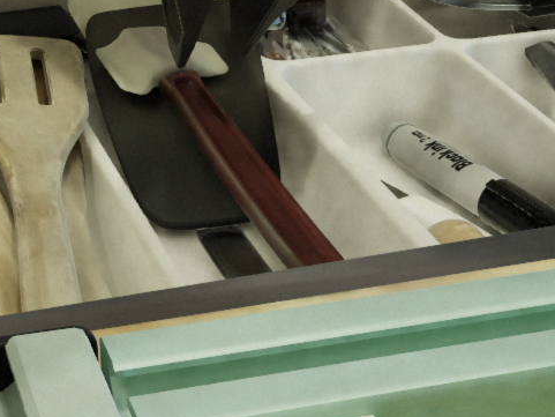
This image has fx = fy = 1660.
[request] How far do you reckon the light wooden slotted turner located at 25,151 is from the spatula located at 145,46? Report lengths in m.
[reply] ~0.112m.
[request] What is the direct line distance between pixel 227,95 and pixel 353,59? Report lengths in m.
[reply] ~0.070m.
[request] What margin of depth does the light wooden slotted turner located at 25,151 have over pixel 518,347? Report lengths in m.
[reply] ~0.341m.
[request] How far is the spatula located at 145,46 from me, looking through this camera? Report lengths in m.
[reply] ~0.739m.
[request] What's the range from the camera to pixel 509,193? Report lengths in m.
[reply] ~0.697m.
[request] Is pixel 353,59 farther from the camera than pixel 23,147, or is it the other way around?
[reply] Pixel 353,59.
